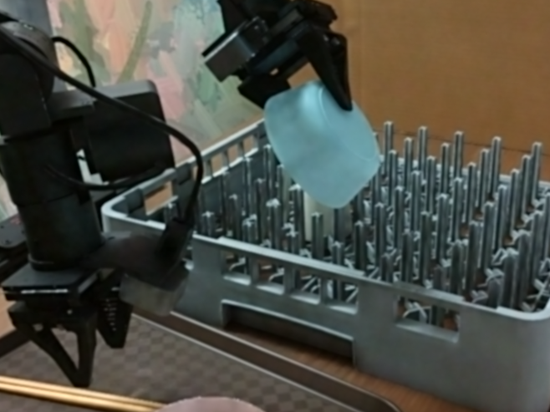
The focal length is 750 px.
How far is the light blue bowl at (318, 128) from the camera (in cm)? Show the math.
Actual size ~ 10.8 cm
Edges: (289, 89), (357, 192)
Apparent size = sqrt((357 - 289)**2 + (192 - 89)**2) = 123 px
Distance from the camera = focal length * actual size / apparent size = 750 * 10.8 / 123 = 65.9 cm
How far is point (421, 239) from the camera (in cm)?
81.1
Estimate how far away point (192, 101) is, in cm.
158.7
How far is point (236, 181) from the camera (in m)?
1.04
